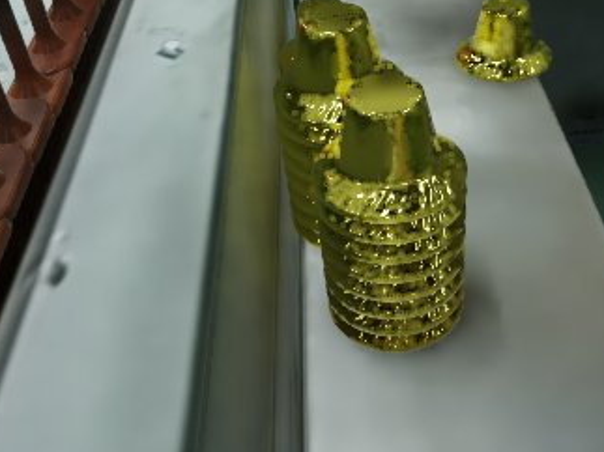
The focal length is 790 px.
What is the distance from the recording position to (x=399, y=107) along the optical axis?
0.47 m

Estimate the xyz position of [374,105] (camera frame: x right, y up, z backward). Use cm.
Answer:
(4.4, 7.3, -47.8)

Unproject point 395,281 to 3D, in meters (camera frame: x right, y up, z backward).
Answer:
(0.062, -0.037, -0.526)

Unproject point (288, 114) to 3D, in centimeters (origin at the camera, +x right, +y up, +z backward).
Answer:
(-1.0, 8.3, -58.7)

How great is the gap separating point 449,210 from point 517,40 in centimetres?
37.3

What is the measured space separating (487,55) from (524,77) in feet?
0.15

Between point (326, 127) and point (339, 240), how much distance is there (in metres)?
0.09

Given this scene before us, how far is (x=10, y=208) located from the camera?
1.396ft

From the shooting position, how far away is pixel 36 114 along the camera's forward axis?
0.49m

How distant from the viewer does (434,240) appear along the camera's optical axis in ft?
1.70

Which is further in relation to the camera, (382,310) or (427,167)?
(382,310)

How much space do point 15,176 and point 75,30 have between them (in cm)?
16.8

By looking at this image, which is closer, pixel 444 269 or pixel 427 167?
pixel 427 167

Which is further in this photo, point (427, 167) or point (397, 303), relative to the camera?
point (397, 303)

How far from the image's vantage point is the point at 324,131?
1.928 ft

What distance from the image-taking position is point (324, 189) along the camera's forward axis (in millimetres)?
514

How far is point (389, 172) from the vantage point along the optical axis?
19.27 inches

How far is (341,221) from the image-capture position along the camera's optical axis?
0.52 metres

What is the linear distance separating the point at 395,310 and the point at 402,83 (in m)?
0.16

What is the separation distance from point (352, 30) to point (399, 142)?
117mm

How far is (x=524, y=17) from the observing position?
80.5 cm
